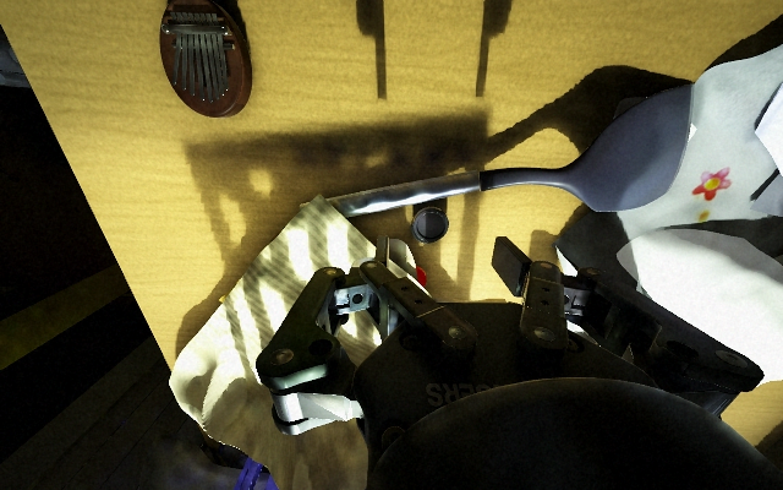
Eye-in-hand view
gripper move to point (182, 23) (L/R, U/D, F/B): 16.7 centimetres to the left, 13.4 centimetres up and 5.0 centimetres forward
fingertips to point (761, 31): 22.8 centimetres to the right, 13.5 centimetres up and 6.9 centimetres forward
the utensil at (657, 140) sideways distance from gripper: 17.3 centimetres to the right
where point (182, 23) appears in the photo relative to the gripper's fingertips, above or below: above
